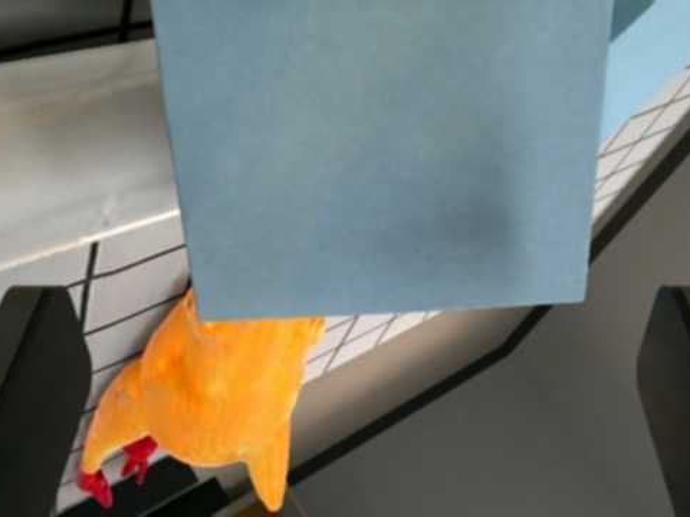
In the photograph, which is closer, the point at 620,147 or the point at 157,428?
the point at 157,428

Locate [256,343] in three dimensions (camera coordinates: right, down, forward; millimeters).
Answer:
(-35, 34, 337)

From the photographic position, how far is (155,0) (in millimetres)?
126

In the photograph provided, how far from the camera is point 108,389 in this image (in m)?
0.383

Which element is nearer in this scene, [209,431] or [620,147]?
[209,431]

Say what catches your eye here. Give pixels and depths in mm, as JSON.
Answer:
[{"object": "orange rubber chicken", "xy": [237, 404], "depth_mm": 347}]

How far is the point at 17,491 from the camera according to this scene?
10.5 cm

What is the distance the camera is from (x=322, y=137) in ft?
0.445

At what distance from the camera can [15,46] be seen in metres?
0.199

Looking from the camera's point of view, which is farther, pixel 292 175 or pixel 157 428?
pixel 157 428

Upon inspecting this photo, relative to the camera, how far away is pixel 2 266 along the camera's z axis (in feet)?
0.618

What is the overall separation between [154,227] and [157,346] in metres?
0.078

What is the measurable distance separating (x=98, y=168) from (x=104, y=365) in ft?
0.651

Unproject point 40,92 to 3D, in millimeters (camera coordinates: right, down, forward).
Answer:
(-66, -36, 184)

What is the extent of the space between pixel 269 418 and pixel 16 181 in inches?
8.05

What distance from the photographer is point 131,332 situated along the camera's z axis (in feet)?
1.173

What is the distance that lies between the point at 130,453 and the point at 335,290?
349 mm

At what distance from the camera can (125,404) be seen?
1.219 feet
